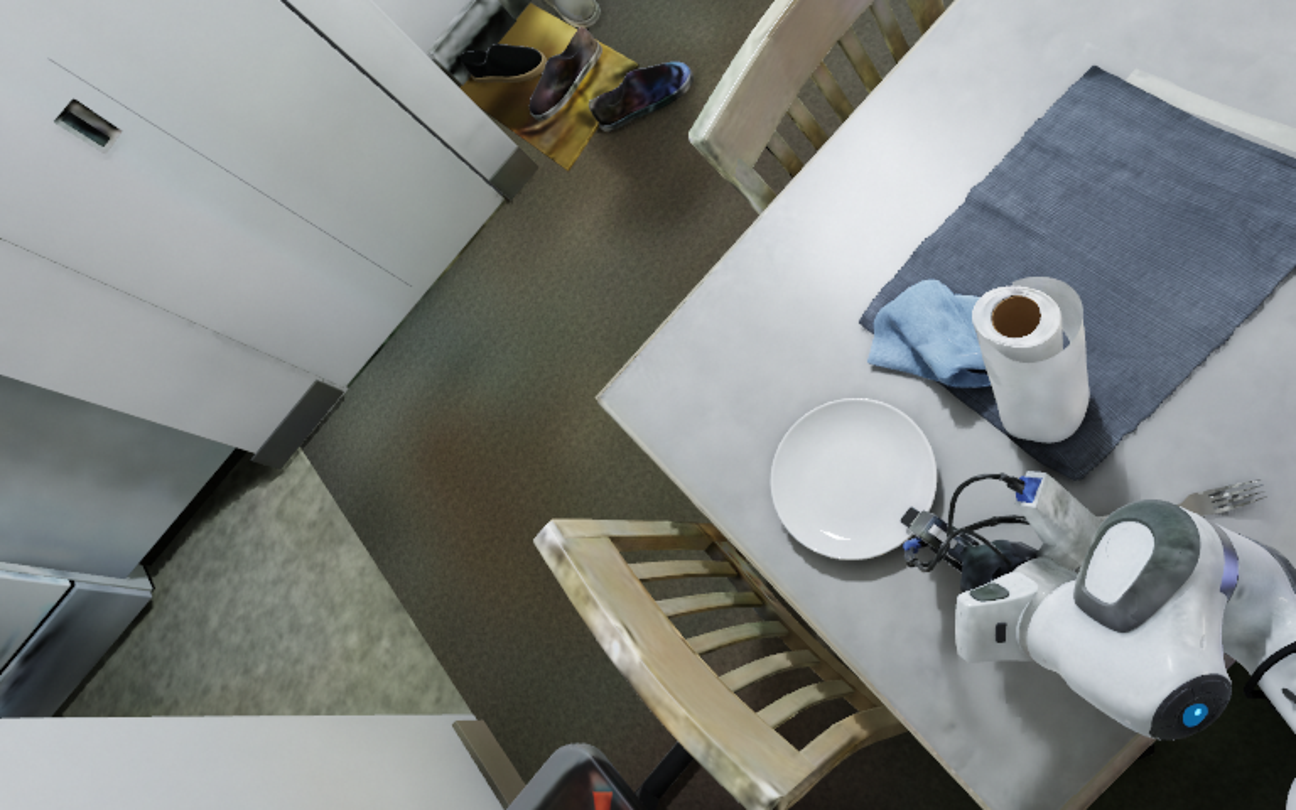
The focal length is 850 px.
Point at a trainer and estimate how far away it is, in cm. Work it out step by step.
Pixel: (566, 75)
Endpoints: (532, 116), (590, 35)
Apparent span = √((590 − 532)² + (116 − 35)²) = 100 px
True span ≈ 28.5 cm
Depth = focal length × true span / apparent span = 850 × 28.5 / 100 = 242.2 cm
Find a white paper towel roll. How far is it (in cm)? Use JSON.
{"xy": [1015, 361], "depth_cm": 71.8}
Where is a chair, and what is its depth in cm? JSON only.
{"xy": [702, 719], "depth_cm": 89.4}
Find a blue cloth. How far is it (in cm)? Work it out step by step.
Pixel: (920, 319)
Endpoints: (925, 377), (949, 288)
Apparent span = √((949 − 925)² + (377 − 288)²) = 92 px
True span ≈ 11.2 cm
Depth = focal length × true span / apparent span = 850 × 11.2 / 92 = 103.5 cm
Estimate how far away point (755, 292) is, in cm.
117.3
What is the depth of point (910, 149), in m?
1.135
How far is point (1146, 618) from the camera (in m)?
0.661
